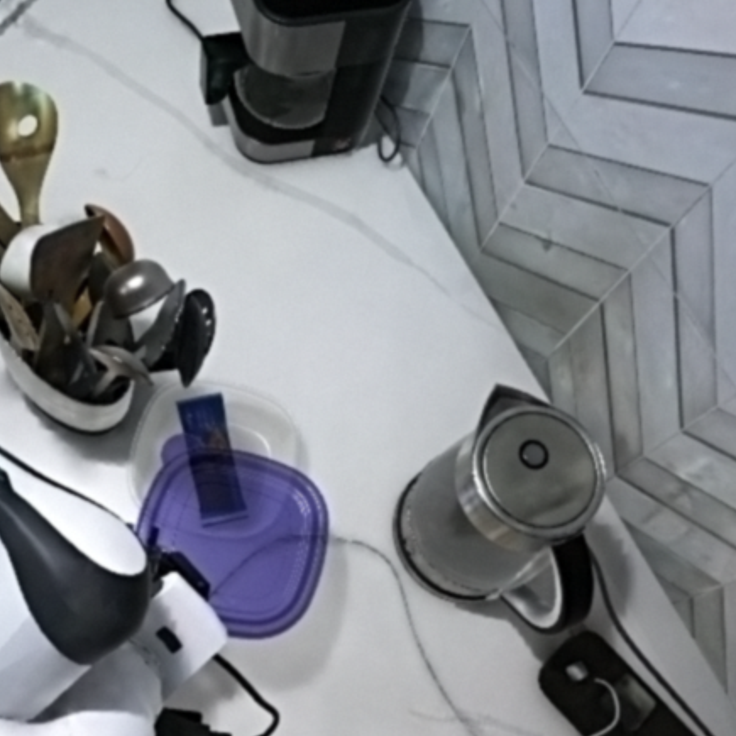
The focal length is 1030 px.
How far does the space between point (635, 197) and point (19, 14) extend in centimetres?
78.2

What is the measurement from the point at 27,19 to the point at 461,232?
582 millimetres

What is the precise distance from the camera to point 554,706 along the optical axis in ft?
3.49

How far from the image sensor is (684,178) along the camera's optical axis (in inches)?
34.13

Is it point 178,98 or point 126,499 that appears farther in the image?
point 178,98

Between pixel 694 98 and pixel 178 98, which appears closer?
pixel 694 98

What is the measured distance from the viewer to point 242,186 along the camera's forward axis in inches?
48.24

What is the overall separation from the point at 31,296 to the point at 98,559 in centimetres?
45.8

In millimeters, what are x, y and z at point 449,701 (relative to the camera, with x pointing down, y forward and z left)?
(340, 1041, -83)

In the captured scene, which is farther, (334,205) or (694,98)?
(334,205)

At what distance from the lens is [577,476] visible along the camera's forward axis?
35.75 inches

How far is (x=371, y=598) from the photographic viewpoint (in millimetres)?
1069

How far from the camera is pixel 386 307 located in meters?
1.20

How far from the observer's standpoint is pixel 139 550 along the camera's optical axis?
2.011ft

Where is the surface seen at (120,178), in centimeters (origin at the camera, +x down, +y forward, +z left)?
(-21.8, 119.7, 28.6)

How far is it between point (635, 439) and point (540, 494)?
22.7 cm

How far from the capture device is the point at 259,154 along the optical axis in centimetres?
121.9
